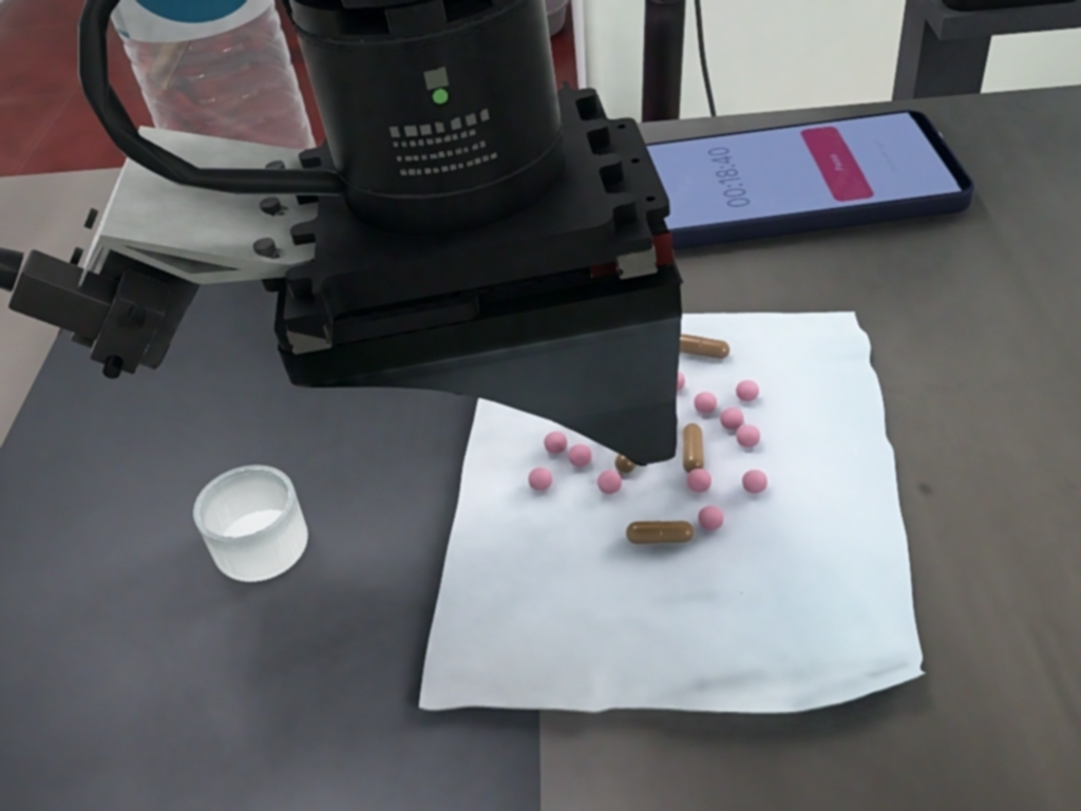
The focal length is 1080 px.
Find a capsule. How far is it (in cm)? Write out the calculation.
Pixel: (649, 536)
Edge pixels: (624, 532), (694, 532)
Size in pixels = 694 - 624 = 70 px
Real size: about 2.1 cm
Depth = focal length * real size / size in pixels = 1080 * 2.1 / 70 = 32.4 cm
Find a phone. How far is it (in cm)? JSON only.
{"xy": [860, 188], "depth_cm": 45.9}
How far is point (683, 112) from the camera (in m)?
1.566
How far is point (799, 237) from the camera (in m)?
0.456
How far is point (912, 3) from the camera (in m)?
0.672
